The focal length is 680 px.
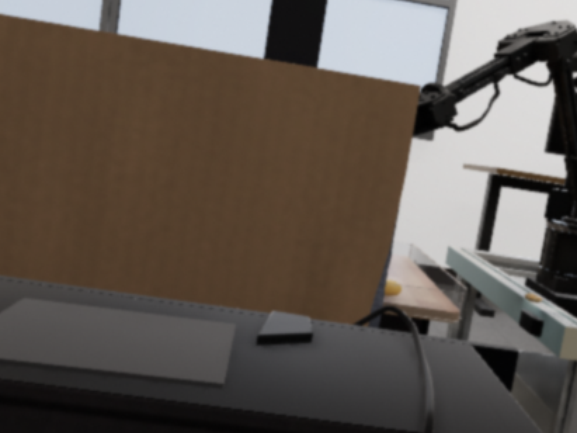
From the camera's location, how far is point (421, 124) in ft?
2.55

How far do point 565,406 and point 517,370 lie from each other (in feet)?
1.21

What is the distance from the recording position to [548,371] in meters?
1.20

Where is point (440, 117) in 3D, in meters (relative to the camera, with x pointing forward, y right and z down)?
(0.762, 0.172, -0.113)

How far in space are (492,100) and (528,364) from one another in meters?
0.61

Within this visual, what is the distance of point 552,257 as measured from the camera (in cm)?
96.5

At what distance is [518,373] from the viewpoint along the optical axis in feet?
3.83

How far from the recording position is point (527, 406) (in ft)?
3.58

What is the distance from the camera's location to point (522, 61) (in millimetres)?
844

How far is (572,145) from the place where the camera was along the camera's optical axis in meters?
0.94

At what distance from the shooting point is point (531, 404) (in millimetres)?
1076

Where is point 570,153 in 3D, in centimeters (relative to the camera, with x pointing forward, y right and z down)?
(95.0, 40.7, -9.1)

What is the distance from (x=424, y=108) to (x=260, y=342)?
0.40 meters

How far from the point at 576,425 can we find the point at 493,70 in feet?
1.48

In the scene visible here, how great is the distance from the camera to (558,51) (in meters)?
0.82

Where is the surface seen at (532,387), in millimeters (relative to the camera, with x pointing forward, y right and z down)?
(1097, 409, 286)
